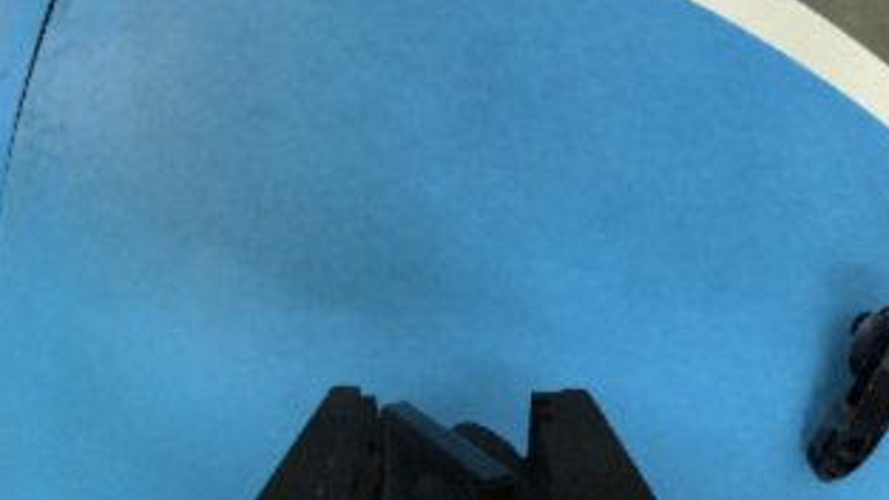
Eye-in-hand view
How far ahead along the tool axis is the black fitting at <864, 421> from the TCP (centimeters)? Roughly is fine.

3 centimeters

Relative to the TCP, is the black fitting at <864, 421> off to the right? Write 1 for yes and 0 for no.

1

